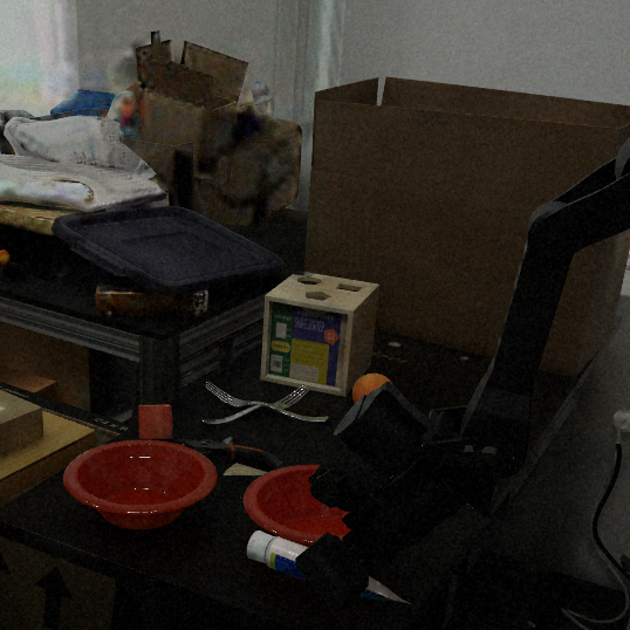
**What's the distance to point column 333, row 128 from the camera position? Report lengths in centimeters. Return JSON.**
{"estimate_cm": 173}

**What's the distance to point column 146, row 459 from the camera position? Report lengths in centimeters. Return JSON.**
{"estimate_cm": 122}

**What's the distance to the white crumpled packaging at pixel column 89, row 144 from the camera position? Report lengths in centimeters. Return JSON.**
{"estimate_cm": 177}

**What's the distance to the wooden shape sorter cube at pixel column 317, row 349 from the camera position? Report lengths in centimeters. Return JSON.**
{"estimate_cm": 152}

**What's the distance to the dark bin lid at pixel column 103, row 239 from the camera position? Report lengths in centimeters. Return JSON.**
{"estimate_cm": 162}

